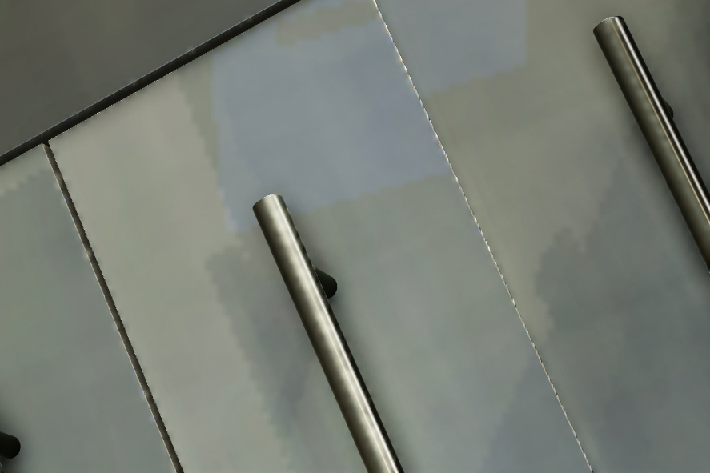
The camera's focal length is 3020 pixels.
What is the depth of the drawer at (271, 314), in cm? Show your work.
Real span ≈ 14.0 cm
Endpoints: (143, 374), (476, 220)
Span in the image = √((476 − 143)² + (374 − 220)²) = 367 px
Distance from the camera = focal length × real span ÷ span in the image = 3020 × 14.0 ÷ 367 = 115.2 cm
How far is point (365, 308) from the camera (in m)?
1.120
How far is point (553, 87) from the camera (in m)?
1.116
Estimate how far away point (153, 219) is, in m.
1.158
